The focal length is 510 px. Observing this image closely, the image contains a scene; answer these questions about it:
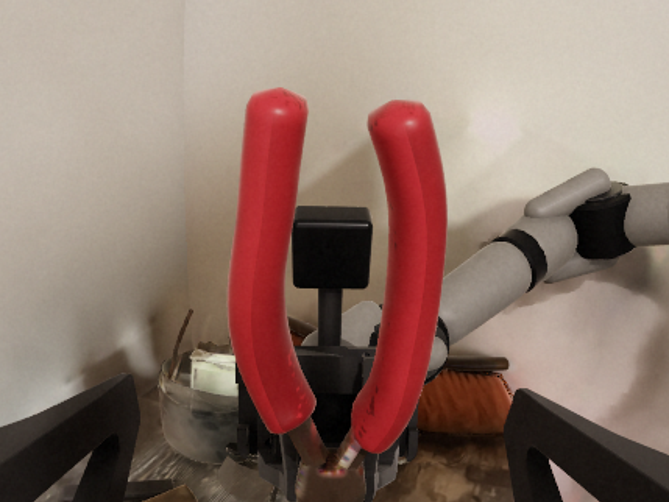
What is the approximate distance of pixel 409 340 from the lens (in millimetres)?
138

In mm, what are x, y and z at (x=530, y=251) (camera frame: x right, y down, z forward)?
(190, -1, 467)

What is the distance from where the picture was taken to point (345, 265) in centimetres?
26.8

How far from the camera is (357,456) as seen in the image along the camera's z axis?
16.7 centimetres

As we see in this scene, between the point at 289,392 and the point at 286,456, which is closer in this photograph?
the point at 289,392

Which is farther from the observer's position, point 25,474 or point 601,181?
point 601,181

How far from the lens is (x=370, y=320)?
0.35 m

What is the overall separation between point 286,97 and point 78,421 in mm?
85

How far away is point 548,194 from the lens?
1.640 feet

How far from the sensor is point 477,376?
615mm

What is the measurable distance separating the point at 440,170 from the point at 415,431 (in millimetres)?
191

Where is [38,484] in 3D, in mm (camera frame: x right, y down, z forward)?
(-46, 36, 64)

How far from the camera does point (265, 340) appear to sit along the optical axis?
141mm

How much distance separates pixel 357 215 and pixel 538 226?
0.968ft

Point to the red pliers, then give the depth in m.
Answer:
[276, 170], 0.120 m

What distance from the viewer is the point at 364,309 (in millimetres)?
361

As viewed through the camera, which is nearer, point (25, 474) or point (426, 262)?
point (25, 474)

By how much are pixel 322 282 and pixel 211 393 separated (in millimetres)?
315
